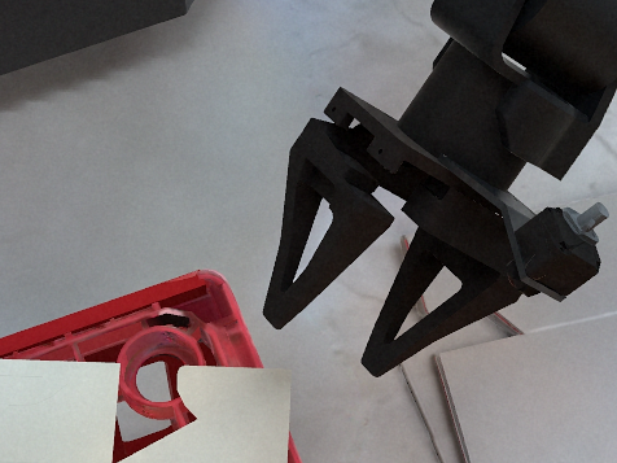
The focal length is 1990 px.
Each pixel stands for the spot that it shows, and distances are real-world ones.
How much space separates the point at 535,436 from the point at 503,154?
1.060 ft

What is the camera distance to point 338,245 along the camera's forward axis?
0.84 meters

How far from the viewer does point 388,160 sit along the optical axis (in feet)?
2.71

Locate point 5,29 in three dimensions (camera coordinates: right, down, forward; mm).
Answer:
(-179, -119, 1178)

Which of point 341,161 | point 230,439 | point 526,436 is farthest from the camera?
point 526,436

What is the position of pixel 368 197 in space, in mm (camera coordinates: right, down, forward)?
(25, -14, 842)

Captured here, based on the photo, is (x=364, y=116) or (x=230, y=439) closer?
(x=364, y=116)

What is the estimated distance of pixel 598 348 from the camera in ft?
3.81

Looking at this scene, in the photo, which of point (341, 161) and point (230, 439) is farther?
point (230, 439)

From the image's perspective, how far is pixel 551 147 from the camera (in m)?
0.86

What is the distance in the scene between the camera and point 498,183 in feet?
2.82

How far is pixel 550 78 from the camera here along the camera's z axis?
865mm

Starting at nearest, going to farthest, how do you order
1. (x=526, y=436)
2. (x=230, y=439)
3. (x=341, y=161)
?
(x=341, y=161) < (x=230, y=439) < (x=526, y=436)

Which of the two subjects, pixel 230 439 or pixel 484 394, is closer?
pixel 230 439

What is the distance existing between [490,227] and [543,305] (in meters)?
0.32

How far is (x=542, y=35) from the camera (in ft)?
2.74

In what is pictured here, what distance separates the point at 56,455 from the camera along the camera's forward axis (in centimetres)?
90.7

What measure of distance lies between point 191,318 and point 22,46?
31.9cm

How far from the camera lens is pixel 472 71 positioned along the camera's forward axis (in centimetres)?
84.6

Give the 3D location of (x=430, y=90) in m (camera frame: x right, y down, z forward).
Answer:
(0.053, -0.061, 0.859)

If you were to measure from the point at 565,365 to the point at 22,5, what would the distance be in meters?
0.38

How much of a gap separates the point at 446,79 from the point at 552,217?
3.60 inches

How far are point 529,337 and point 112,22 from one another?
31.6cm
